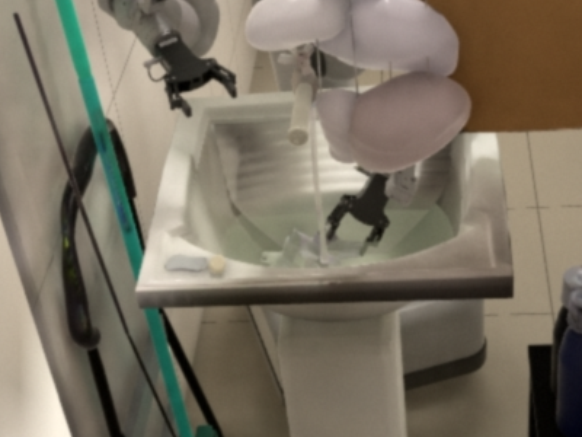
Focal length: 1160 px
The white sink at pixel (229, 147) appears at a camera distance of 2.14 metres.
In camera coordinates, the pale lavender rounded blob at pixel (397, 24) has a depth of 1.53 metres.
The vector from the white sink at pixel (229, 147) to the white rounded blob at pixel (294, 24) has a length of 0.62 metres.
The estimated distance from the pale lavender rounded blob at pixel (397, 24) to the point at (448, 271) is 0.38 metres.
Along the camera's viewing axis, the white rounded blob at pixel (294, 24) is 1.53 metres out.
